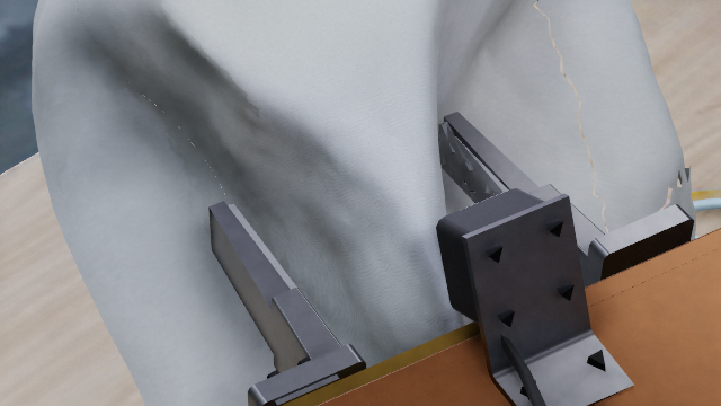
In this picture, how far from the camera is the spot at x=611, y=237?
About 452mm.
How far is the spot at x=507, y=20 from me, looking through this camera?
About 538mm.
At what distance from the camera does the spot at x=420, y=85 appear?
About 449mm.
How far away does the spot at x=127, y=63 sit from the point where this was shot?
About 478mm.
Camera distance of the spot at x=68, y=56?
About 503mm.
